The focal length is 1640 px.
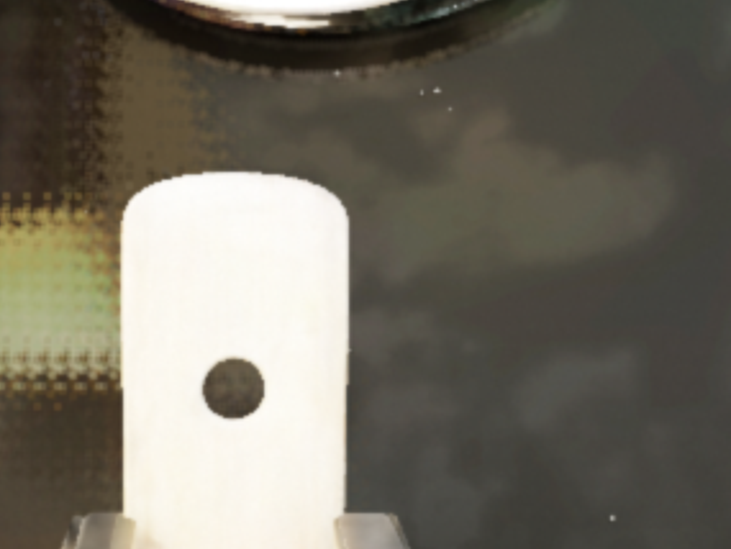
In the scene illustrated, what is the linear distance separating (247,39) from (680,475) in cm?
15.2

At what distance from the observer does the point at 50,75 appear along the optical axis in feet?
1.354

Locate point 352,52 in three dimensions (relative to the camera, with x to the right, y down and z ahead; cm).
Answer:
(-0.3, -5.4, 40.5)

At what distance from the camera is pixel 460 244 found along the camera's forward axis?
0.379 m

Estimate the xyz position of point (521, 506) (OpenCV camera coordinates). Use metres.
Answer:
(0.033, 0.049, 0.351)

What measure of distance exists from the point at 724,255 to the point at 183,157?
0.422ft

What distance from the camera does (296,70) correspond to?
15.94 inches

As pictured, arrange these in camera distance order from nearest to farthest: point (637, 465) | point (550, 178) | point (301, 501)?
point (301, 501)
point (637, 465)
point (550, 178)

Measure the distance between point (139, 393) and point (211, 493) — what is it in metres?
0.013

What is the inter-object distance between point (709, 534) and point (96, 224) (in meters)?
0.159

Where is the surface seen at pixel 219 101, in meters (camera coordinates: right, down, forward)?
(-0.036, -0.043, 0.404)

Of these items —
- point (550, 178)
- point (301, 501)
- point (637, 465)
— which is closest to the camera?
point (301, 501)

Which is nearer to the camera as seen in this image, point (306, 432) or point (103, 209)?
point (306, 432)

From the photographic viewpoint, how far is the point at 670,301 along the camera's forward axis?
0.367 metres

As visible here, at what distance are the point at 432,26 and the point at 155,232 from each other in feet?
0.784

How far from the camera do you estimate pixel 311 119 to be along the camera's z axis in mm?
398

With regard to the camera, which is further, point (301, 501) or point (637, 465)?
point (637, 465)

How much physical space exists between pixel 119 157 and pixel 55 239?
0.026 m

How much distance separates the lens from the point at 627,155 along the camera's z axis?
383mm

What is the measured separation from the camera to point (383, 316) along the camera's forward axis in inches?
14.73

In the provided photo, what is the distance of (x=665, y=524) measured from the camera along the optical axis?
345mm

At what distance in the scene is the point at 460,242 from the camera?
1.246 feet
